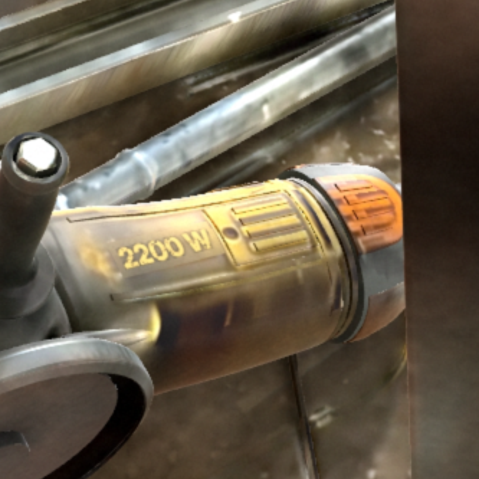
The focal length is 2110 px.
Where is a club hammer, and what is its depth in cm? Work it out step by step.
Location: (320, 71)
Edge pixels: (220, 100), (242, 140)
Span in the image = sqrt((242 - 220)^2 + (140 - 100)^2) = 46 px
Real span ≈ 3.0 cm
Distance = focal length * real span / span in the image = 2110 * 3.0 / 46 = 137.6 cm
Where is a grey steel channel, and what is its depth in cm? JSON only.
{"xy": [48, 46], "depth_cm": 140.8}
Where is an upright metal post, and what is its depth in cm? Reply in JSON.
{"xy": [462, 128], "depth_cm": 72.6}
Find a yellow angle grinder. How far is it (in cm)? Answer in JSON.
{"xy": [36, 377], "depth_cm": 106.1}
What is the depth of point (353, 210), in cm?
124.8
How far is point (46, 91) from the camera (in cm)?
134.1
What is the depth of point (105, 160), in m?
1.365
